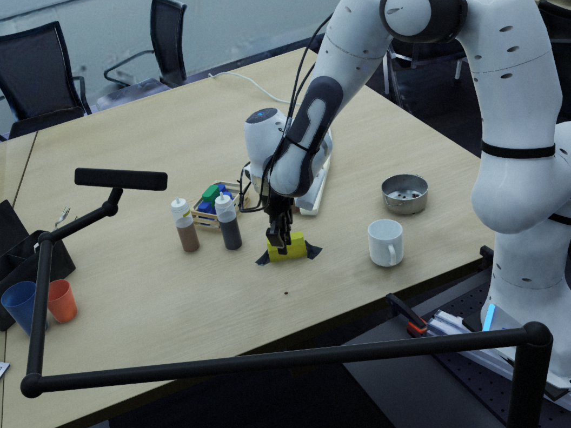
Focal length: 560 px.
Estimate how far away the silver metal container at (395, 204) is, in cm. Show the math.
Actual size ≈ 11.3 cm
Opposite edges: (382, 194), (427, 194)
Size in pixels = 427 - 382 = 45 px
Depth = focal length · actual size / size in pixels = 560 · 11.3 / 45 = 140.6 cm
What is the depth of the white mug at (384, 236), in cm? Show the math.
Actual size ≈ 11.0 cm
Opposite edges: (384, 219), (386, 266)
Size in pixels = √((386 - 384)² + (266 - 219)²) = 47 px
Depth = focal length · actual size / size in pixels = 560 · 11.0 / 47 = 131.1 cm
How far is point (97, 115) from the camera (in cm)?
243.5
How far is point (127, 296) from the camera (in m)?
1.425
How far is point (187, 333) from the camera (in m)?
1.282
